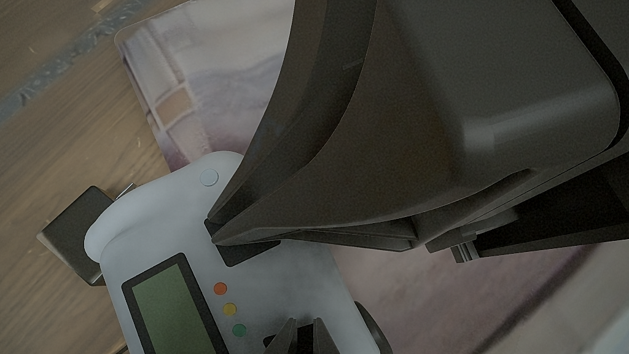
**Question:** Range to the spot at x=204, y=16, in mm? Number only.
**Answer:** 248

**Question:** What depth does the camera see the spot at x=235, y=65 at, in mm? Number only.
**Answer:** 235

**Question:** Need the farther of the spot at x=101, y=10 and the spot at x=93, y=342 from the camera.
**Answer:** spot at x=101, y=10

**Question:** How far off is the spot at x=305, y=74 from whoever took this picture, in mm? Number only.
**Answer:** 64

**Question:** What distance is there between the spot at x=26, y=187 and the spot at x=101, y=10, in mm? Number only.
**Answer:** 176

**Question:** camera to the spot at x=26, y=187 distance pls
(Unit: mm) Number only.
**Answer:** 224

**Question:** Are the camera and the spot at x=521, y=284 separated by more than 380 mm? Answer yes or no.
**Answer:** No.

